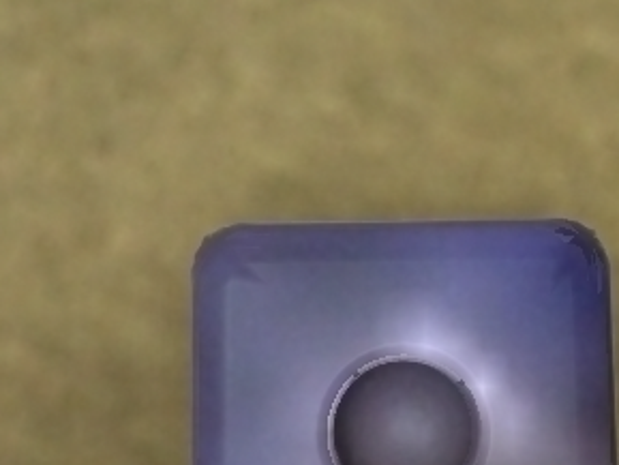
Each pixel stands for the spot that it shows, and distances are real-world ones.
The distance of point (157, 103) from point (478, 298) is about 5.2 cm.
Point (378, 168) is at a depth of 14.3 cm.
Point (442, 63) has a depth from the camera of 14.4 cm.
The distance of point (210, 33) from point (378, 168) is about 2.3 cm.
Point (82, 429) and point (583, 198) sit about 5.8 cm from each other.
From the camera's viewpoint, the farther of point (82, 429) and point (478, 298) is point (82, 429).
Point (583, 198) is at a depth of 14.1 cm.
